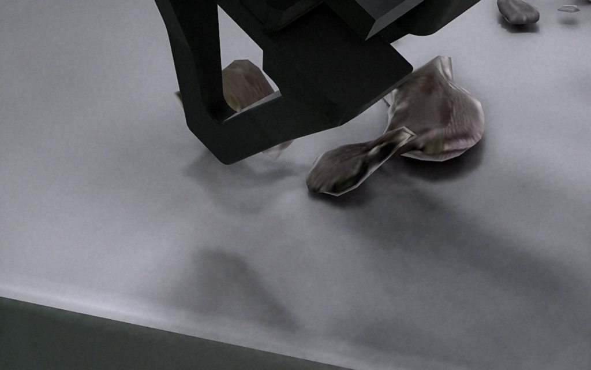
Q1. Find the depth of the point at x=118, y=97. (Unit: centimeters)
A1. 40.7

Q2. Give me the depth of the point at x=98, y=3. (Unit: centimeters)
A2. 44.6

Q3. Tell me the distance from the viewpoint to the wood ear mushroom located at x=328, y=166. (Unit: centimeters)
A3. 37.0

